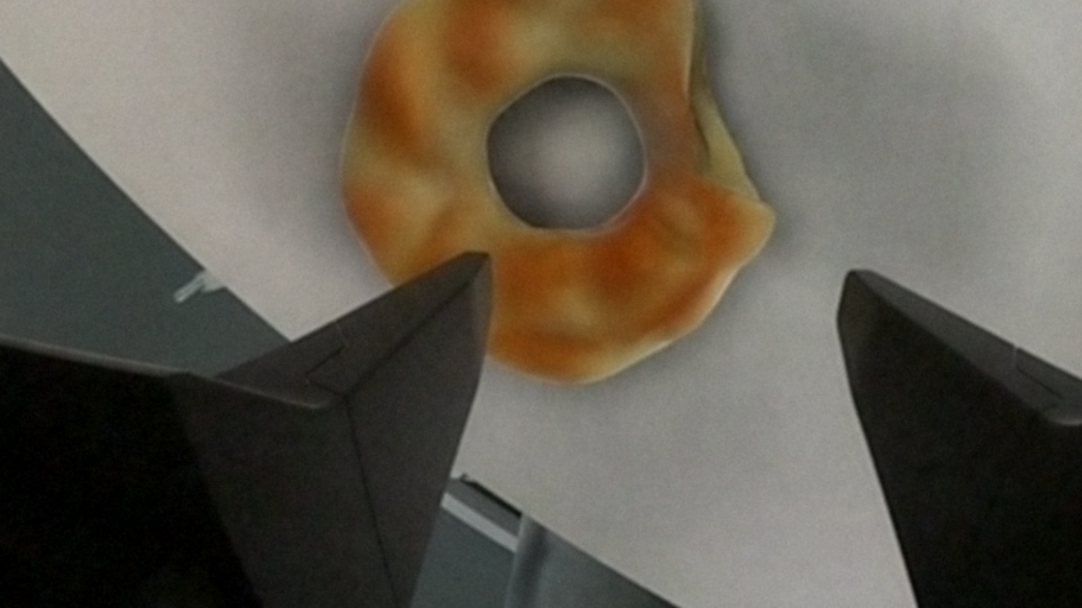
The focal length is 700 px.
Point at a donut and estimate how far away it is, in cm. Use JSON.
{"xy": [669, 267], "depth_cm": 14.8}
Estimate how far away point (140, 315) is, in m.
1.00
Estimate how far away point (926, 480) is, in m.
0.08
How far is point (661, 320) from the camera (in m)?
0.15
